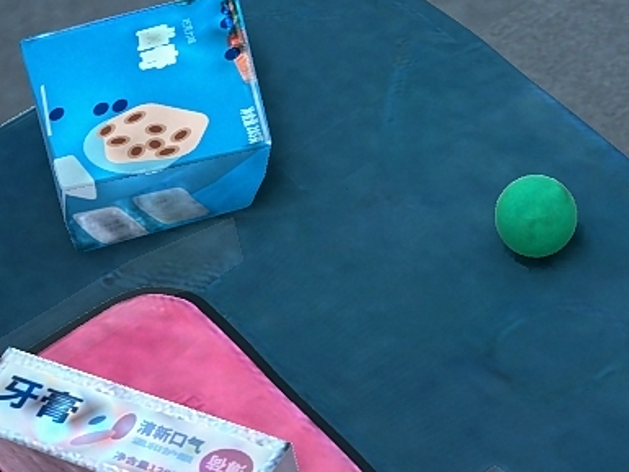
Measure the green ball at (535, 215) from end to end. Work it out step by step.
Actual size: about 5.1 cm
Edges: (535, 174), (535, 258)
Size in pixels = 258 - 174 = 84 px
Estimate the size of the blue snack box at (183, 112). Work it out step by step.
Actual size: about 14.1 cm
Edges: (45, 146), (259, 94)
Size in pixels = sqrt((259 - 45)^2 + (146 - 94)^2) = 220 px
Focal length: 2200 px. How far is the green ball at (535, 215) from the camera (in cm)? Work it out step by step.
Depth = focal length * actual size / size in pixels = 2200 * 5.1 / 84 = 133.6 cm
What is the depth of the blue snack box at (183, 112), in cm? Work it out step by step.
Depth = focal length * actual size / size in pixels = 2200 * 14.1 / 220 = 141.0 cm
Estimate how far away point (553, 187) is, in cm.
133.8
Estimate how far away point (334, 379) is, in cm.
131.5
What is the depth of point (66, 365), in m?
1.345
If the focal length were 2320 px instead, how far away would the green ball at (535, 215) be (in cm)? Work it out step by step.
Depth = focal length * actual size / size in pixels = 2320 * 5.1 / 84 = 140.9 cm
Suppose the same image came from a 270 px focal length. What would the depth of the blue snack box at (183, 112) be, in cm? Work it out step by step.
Depth = focal length * actual size / size in pixels = 270 * 14.1 / 220 = 17.3 cm
